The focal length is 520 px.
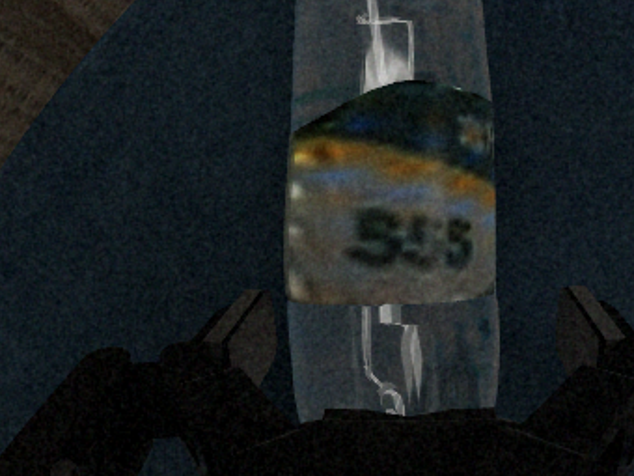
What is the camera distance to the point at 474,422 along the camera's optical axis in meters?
0.082

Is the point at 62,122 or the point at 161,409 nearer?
the point at 161,409

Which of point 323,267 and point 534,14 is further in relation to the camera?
point 534,14

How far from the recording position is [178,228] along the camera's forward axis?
0.211 meters

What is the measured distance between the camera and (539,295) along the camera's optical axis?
18.4 cm

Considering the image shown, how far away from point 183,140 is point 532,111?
0.145 m

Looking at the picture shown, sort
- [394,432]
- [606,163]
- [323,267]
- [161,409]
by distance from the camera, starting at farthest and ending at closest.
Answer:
[606,163], [323,267], [161,409], [394,432]

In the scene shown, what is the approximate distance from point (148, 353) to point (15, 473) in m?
0.141

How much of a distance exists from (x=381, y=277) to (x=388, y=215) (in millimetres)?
16

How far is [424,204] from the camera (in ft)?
0.426

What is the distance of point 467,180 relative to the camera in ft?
0.444

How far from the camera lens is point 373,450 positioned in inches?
3.08

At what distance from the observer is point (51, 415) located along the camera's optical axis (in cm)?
8.9

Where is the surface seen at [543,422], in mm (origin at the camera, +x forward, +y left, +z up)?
(70, -33, -29)

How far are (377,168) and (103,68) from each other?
163 millimetres

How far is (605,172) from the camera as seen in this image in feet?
0.594

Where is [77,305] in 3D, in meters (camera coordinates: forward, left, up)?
(0.219, 0.110, -0.031)

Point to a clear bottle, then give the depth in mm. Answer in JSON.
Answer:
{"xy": [405, 303], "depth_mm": 129}
